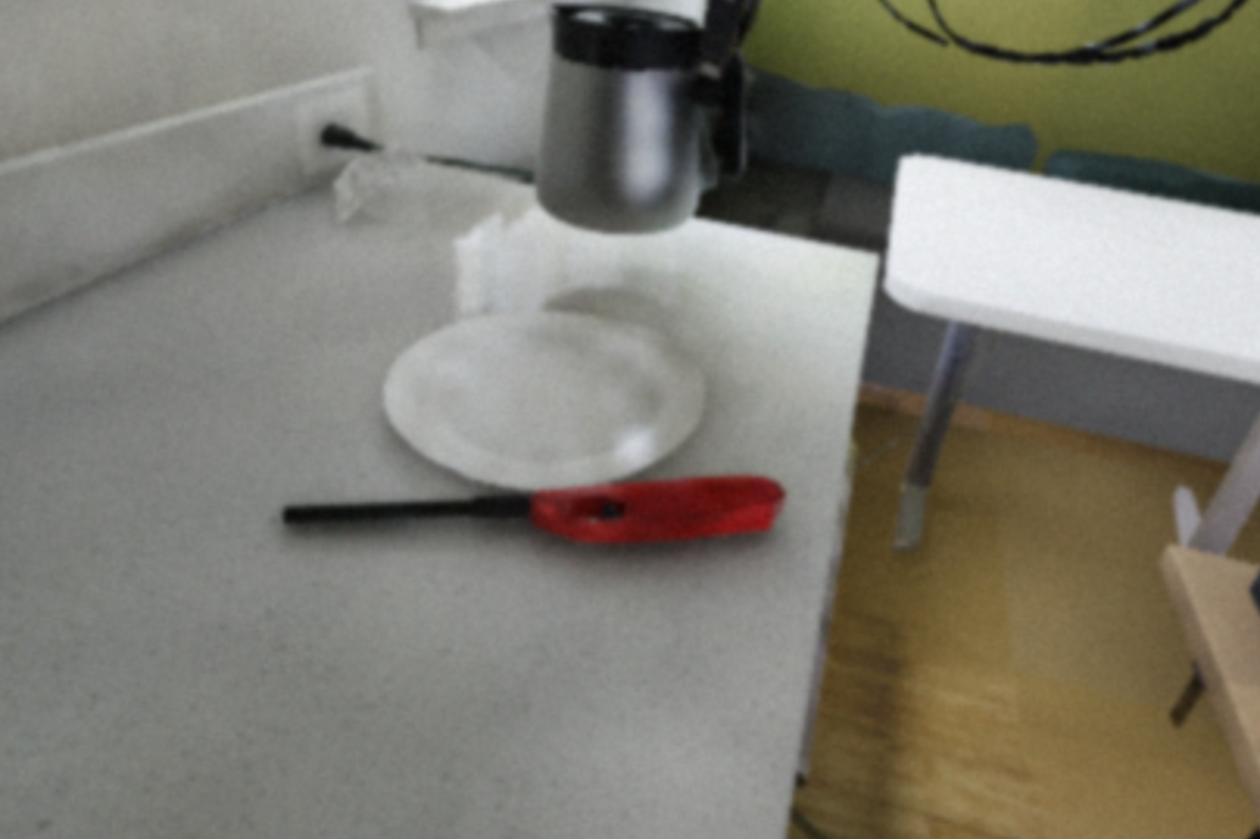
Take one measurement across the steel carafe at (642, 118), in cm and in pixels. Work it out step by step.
True size: about 13.5 cm
Edge pixels: (543, 117), (698, 120)
Size in the image = sqrt((698 - 543)^2 + (120 - 117)^2) = 155 px
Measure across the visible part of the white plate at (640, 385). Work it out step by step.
True size: about 22.0 cm
Edge pixels: (383, 400), (704, 400)
Size in the image = 704 - 383 = 321 px
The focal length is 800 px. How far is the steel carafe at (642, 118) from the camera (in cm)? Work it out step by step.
Depth = focal length * true size / size in the image = 800 * 13.5 / 155 = 69.7 cm
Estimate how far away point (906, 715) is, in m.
1.47
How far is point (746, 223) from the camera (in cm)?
216.5
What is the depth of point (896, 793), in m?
1.34
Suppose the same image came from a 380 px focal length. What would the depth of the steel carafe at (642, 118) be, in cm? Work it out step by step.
Depth = focal length * true size / size in the image = 380 * 13.5 / 155 = 33.1 cm
